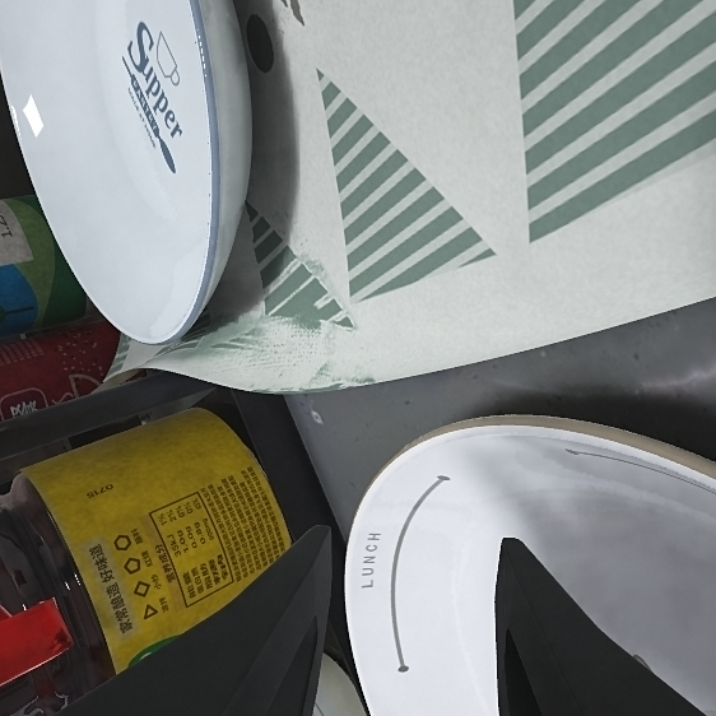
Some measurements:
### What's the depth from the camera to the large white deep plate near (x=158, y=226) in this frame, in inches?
12.1

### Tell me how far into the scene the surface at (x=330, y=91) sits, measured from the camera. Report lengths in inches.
7.8

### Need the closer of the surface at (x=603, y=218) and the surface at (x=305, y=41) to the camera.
surface at (x=603, y=218)

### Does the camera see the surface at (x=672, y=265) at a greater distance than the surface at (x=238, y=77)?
nope

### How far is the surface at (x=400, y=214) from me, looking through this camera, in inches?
7.5

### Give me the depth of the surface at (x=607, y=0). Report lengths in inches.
5.0

